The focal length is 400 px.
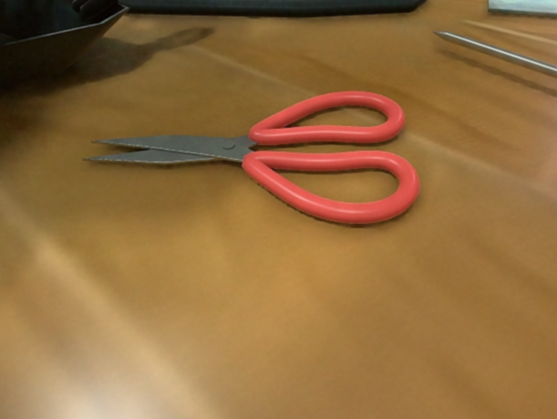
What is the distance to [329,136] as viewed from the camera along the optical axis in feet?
0.641

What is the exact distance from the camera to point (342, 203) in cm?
16.2

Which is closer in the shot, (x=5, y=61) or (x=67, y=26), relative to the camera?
(x=5, y=61)

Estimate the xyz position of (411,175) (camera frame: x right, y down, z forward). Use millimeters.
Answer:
(58, -15, 168)

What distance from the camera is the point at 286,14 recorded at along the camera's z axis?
30.6 cm

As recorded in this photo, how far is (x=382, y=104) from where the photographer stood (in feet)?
0.681

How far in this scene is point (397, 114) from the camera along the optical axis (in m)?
0.198

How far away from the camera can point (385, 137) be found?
0.192 metres

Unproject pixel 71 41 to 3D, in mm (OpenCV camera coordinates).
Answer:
(-120, -100, 245)

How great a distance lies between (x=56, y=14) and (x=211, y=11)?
10.8cm

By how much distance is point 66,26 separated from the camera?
28.7 cm

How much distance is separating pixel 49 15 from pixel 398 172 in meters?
0.273

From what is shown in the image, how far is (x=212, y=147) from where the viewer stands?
198mm

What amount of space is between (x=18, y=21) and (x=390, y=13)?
0.916ft

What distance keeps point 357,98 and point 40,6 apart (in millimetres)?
241
